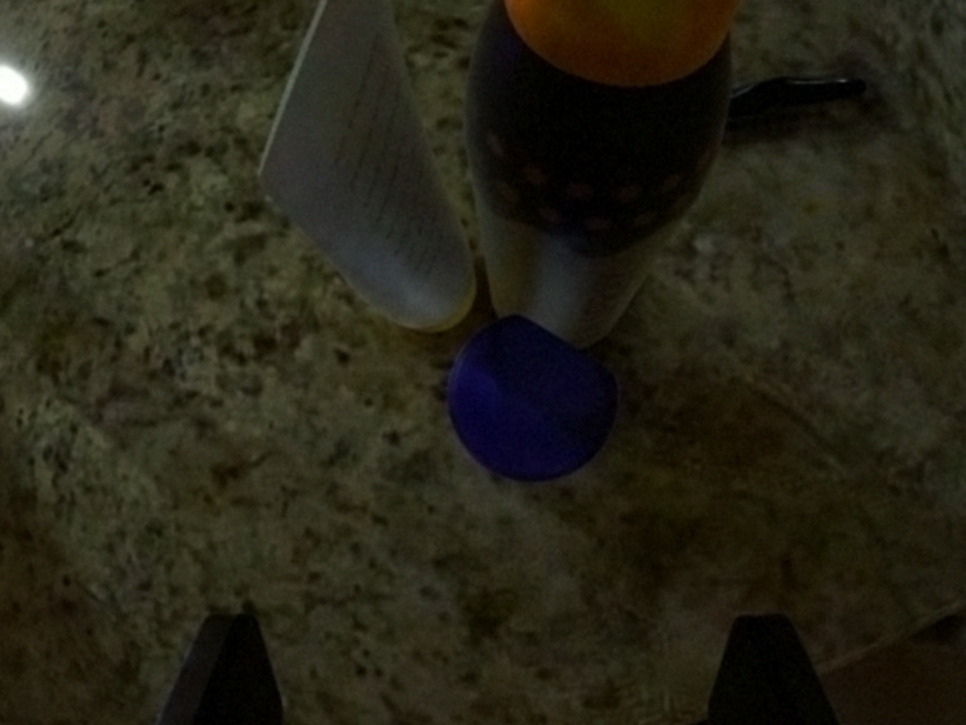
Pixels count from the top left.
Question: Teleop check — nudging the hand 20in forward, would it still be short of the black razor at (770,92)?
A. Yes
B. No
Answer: B. No

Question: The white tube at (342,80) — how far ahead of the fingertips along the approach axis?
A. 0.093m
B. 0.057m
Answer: B. 0.057m

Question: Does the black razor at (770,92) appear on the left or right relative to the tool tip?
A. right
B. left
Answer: A. right

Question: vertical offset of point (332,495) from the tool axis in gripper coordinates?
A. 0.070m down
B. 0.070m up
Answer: A. 0.070m down

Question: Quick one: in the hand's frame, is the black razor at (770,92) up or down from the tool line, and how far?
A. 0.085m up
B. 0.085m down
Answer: A. 0.085m up

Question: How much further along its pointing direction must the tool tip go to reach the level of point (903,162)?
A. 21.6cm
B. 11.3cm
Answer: A. 21.6cm

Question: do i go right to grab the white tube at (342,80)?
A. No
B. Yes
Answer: A. No

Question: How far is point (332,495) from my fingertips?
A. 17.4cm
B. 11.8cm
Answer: A. 17.4cm

